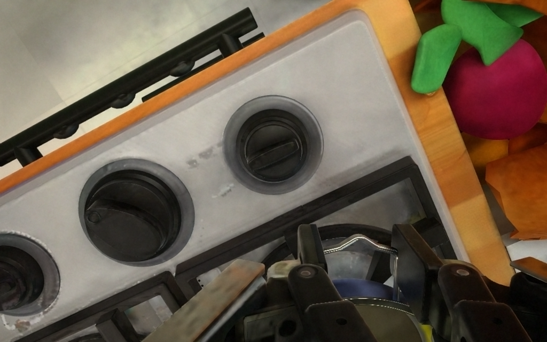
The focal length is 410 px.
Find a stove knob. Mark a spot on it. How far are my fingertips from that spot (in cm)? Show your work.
Where the fingertips would meet: pixel (353, 242), depth ≈ 16.9 cm
Stove knob: pixel (268, 137), depth ≈ 18.9 cm
Forward = object depth - fingertip depth = 18.9 - 16.9 = 2.0 cm
Right of the fingertips ≈ -3.5 cm
Down from the fingertips ≈ -4.5 cm
Straight-line distance = sqrt(forward^2 + right^2 + down^2) = sqrt(2.0^2 + (-3.5)^2 + (-4.5)^2) = 6.0 cm
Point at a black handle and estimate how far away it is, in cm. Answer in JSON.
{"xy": [57, 129], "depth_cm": 27.9}
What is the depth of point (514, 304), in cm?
11.5
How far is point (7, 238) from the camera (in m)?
0.218
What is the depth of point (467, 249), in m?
0.239
